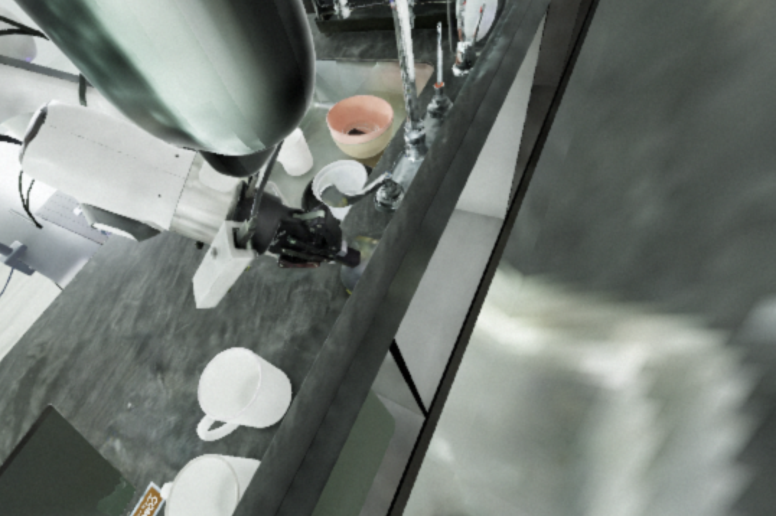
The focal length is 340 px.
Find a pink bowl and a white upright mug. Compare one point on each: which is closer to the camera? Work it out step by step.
Pink bowl: pixel (339, 113), depth ≈ 82.1 cm
White upright mug: pixel (245, 395), depth ≈ 45.5 cm
Compare the depths: 45.5 < 82.1
Closer: white upright mug
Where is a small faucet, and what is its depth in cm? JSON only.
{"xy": [466, 59], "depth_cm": 64.1}
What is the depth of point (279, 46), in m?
0.156
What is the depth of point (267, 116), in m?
0.173
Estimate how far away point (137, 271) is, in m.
0.640
